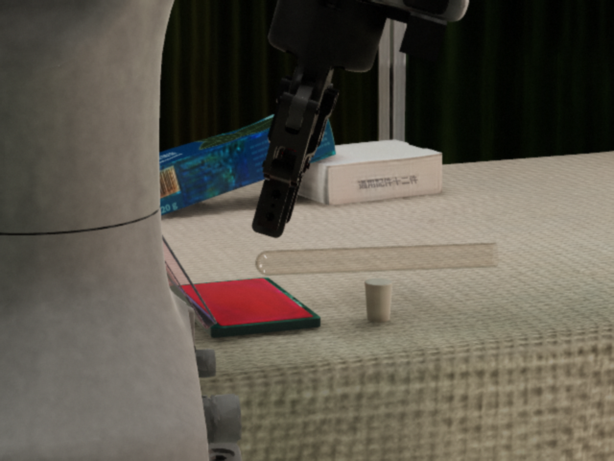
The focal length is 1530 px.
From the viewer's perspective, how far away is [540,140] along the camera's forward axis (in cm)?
201.5

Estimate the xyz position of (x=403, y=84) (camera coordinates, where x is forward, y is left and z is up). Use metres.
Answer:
(2.006, -0.127, 0.191)

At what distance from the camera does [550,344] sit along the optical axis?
1.04 meters

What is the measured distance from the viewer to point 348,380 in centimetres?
98.8

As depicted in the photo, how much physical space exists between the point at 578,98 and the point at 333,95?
1021 mm

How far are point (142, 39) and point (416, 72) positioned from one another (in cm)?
133.9

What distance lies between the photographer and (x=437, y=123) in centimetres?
202.3

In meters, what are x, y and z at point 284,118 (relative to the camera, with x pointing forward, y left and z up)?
(0.997, 0.015, 0.073)

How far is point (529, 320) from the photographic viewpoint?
1.08m

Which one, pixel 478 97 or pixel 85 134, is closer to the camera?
pixel 85 134

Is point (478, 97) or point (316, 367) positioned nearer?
point (316, 367)

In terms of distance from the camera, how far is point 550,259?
125.5 centimetres

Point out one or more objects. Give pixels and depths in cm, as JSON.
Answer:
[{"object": "small white cylinder", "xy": [377, 307], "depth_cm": 107.2}, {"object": "transparent glass cylinder", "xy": [385, 260], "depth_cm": 120.5}, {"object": "white box", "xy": [423, 166], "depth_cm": 151.2}]

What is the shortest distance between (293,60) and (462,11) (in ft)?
2.92

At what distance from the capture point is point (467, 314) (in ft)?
3.60

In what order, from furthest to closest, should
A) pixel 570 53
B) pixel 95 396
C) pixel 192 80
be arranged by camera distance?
pixel 570 53
pixel 192 80
pixel 95 396

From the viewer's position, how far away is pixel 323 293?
1155 mm

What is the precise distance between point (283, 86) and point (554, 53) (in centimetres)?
101.6
